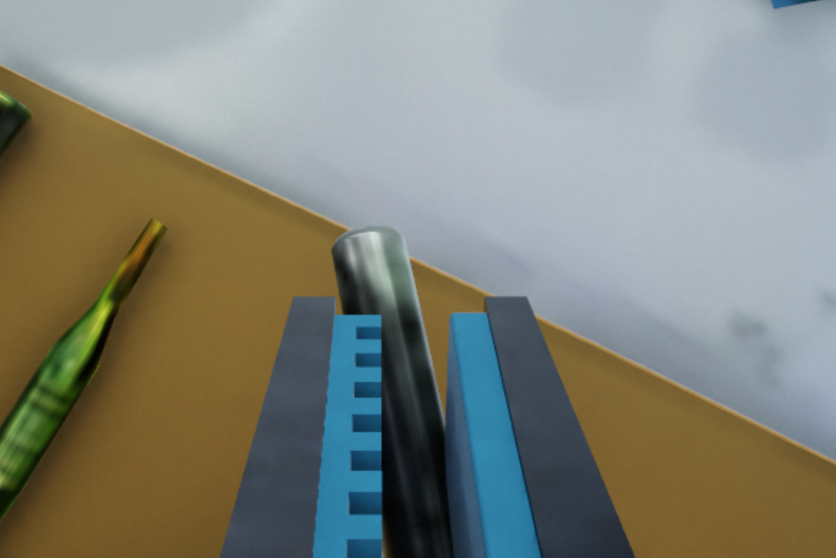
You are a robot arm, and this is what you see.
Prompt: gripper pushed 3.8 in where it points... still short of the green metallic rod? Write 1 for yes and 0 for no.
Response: 0

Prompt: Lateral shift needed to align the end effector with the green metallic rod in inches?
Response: left: 2.5 in

